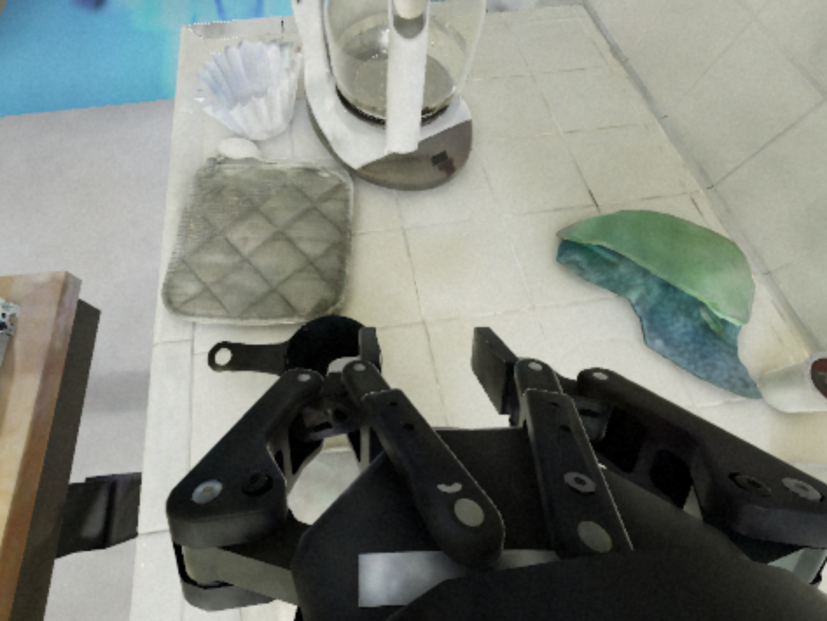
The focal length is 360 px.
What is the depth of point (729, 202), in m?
0.40
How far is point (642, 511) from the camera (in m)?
0.07
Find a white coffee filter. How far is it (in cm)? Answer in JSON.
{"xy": [257, 86], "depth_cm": 48.3}
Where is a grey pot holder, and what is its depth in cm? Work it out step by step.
Position in the image: (252, 252)
Edge pixels: (177, 233), (349, 256)
Size in pixels = √((349 − 177)² + (256 − 233)²) = 174 px
Real size ≈ 18.7 cm
Distance from the camera = focal length × real size ÷ size in pixels = 360 × 18.7 ÷ 174 = 38.7 cm
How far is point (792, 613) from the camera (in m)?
0.03
